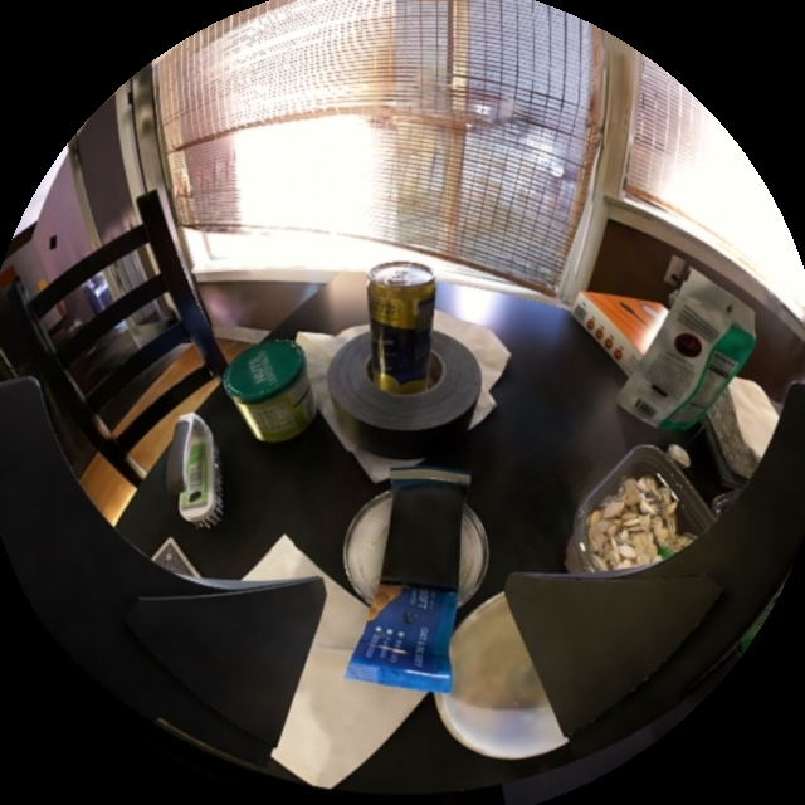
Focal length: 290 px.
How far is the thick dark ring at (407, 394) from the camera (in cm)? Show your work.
Real size ≈ 13.5 cm
Edge pixels: (331, 396), (479, 393)
Apparent size = √((479 − 331)² + (396 − 393)²) = 148 px
Distance = focal length × real size / apparent size = 290 × 13.5 / 148 = 26.5 cm
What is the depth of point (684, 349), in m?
0.210
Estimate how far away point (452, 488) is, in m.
0.169
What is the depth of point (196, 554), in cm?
19.2
